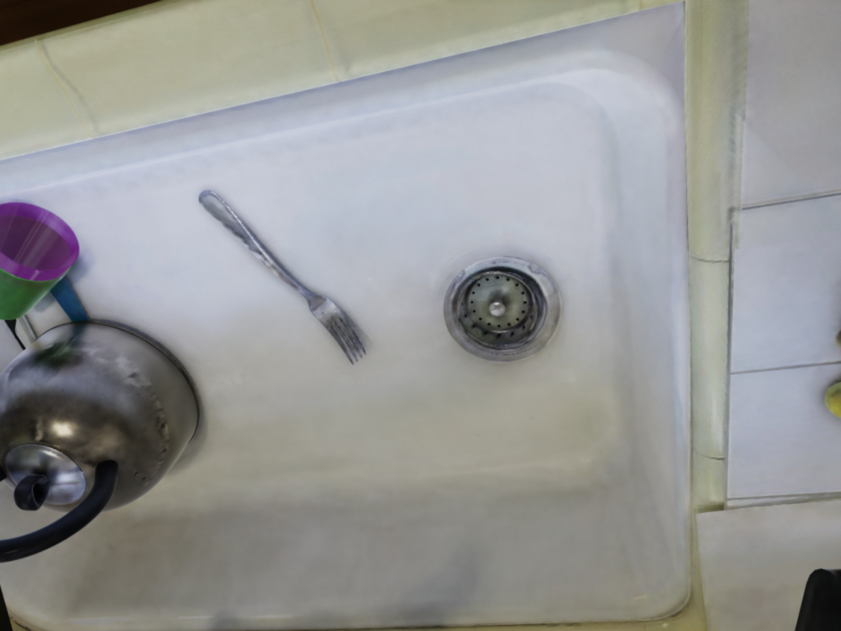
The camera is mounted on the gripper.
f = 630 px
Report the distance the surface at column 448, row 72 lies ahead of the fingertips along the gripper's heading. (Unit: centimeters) About 31.8 cm along the axis.
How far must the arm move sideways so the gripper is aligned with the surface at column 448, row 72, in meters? 0.014 m to the right to line up with the surface at column 448, row 72.
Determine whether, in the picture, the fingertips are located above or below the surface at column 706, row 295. The fingertips appear below the surface at column 706, row 295 in the picture.
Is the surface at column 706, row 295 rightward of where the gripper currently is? Yes.
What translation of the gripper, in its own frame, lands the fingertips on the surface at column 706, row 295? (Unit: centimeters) The TCP reaches the surface at column 706, row 295 after a tool-frame translation of 17.3 cm to the right, 4.2 cm down and 30.7 cm forward.
